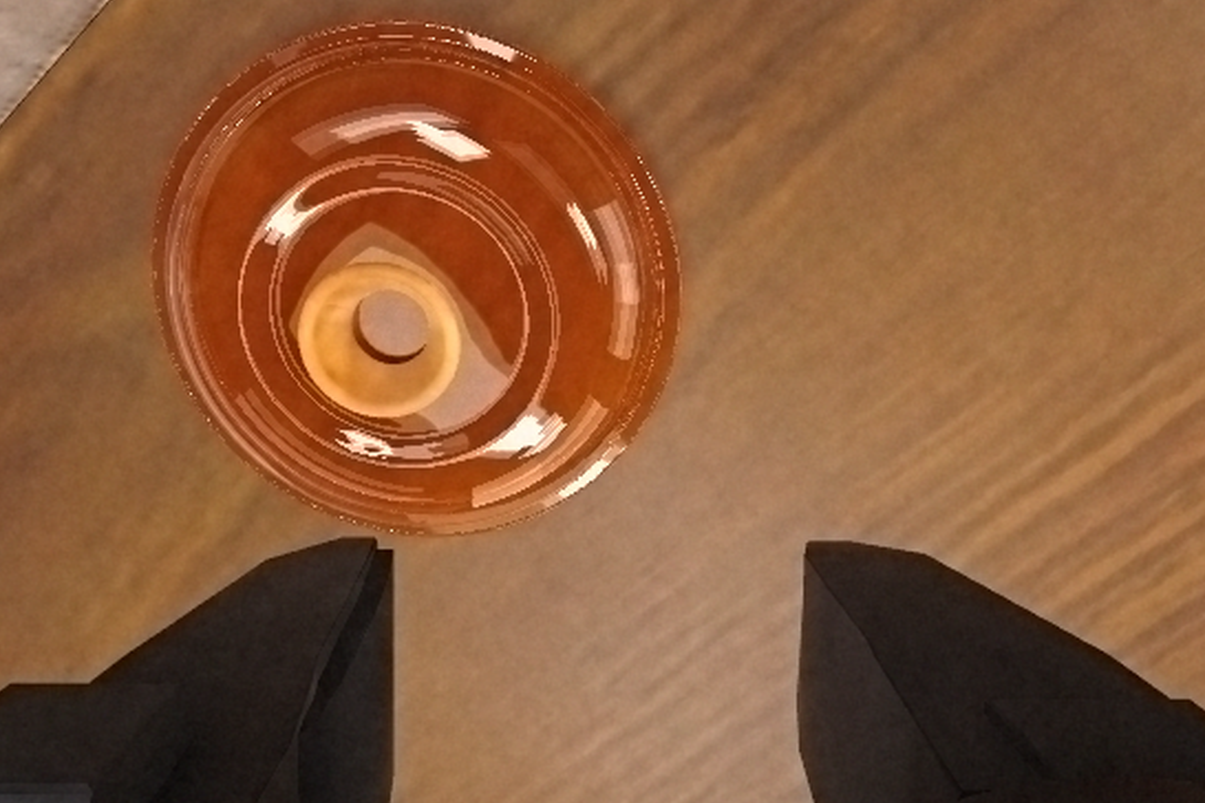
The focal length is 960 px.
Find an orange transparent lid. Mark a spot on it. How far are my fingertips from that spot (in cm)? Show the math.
Where the fingertips would meet: pixel (596, 645), depth ≈ 9.9 cm
Orange transparent lid: pixel (427, 298), depth ≈ 13.5 cm
Forward = object depth − fingertip depth = 13.5 − 9.9 = 3.6 cm
Right of the fingertips ≈ -2.3 cm
Down from the fingertips ≈ -3.7 cm
Total distance = √(forward² + right² + down²) = √(3.6² + (-2.3)² + (-3.7)²) = 5.7 cm
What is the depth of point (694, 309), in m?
0.161
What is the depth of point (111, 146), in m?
0.158
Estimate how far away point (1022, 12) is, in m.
0.144
